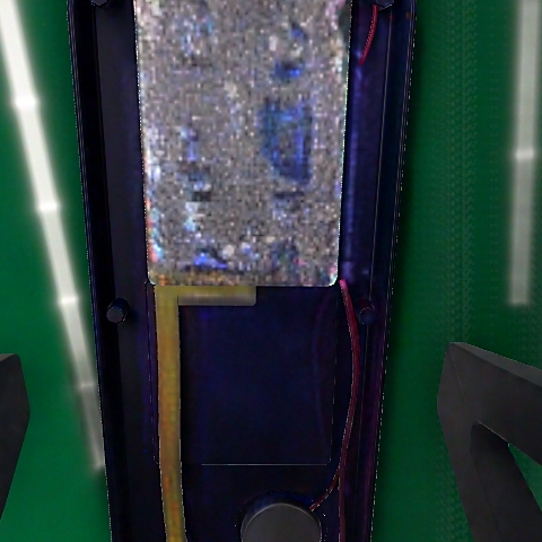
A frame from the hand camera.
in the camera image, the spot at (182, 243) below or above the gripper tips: Above
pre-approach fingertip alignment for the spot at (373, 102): 0.02 m right and 0.05 m up
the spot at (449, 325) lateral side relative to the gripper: Right
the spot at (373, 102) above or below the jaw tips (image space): Above
